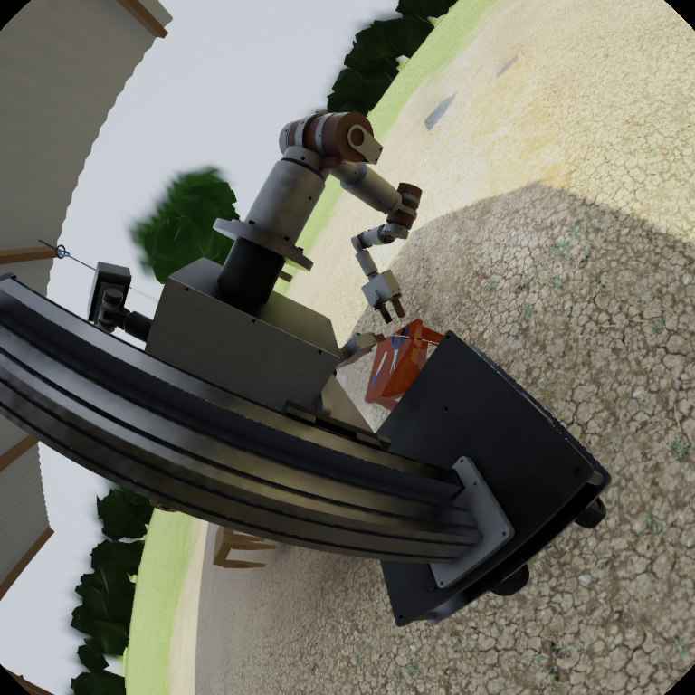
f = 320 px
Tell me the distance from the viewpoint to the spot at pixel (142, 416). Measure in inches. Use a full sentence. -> From the lens, the spot at pixel (142, 416) is about 12 inches away.
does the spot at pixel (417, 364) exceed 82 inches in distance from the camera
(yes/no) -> no
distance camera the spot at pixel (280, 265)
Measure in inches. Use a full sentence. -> The range from the camera to the spot at pixel (280, 265) is 19 inches.
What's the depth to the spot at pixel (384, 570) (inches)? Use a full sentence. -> The depth of the spot at pixel (384, 570) is 23 inches.
